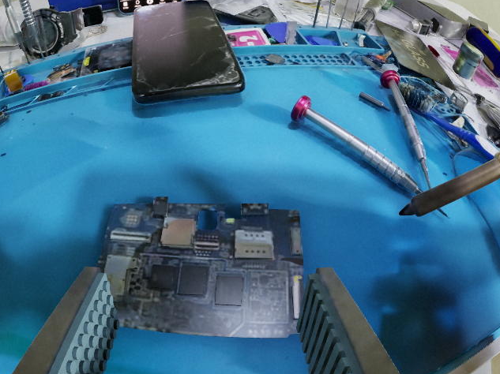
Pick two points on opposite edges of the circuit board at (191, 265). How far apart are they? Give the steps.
True span ~ 9.3 cm
Edge pixels: (97, 260), (304, 273)
Span in the image = sqrt((304 - 97)**2 + (273 - 260)**2) = 207 px
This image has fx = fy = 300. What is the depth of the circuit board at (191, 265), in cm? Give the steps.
Depth = focal length * true span / span in the image = 300 * 9.3 / 207 = 13.5 cm
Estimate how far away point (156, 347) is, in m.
0.11
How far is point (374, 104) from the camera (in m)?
0.20
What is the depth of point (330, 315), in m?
0.07
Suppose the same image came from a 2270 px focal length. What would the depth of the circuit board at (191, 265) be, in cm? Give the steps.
Depth = focal length * true span / span in the image = 2270 * 9.3 / 207 = 102.0 cm
